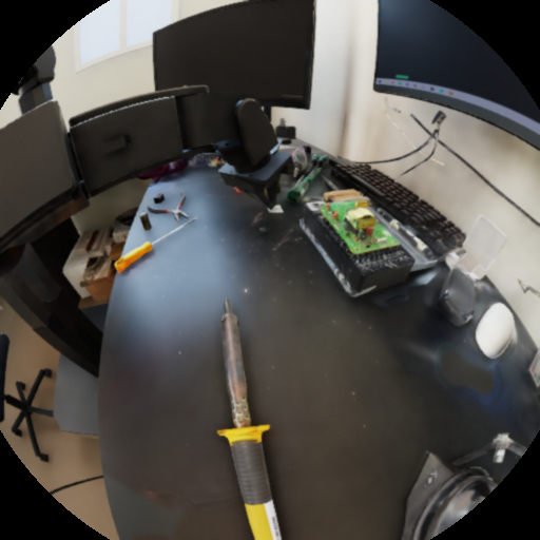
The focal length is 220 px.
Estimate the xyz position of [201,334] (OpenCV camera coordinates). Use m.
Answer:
(-0.068, 0.065, 0.201)

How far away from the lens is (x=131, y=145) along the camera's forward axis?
13.9cm

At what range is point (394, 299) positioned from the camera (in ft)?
0.765

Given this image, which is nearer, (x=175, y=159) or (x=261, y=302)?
(x=175, y=159)

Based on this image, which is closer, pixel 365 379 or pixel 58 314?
pixel 365 379

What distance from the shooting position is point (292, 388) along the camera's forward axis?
6.51 inches

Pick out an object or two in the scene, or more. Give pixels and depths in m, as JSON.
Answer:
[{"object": "yellow handled screwdriver", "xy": [135, 255], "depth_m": 0.270}, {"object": "soldering iron", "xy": [257, 487], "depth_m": 0.091}, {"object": "green circuit board", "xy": [354, 225], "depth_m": 0.232}]

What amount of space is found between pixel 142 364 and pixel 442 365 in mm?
312

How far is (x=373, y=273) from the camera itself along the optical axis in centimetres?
21.2

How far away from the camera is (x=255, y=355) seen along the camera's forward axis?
18.8 centimetres

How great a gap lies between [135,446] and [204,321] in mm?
146

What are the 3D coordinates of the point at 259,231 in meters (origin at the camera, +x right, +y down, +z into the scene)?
(-0.015, -0.059, 0.325)

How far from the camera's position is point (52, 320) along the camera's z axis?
363mm

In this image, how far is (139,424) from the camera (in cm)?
13.0

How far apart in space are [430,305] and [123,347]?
0.367 meters

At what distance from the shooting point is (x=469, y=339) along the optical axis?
182 millimetres

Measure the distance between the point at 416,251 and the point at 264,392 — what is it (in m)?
0.303

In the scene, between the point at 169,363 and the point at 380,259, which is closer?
the point at 169,363
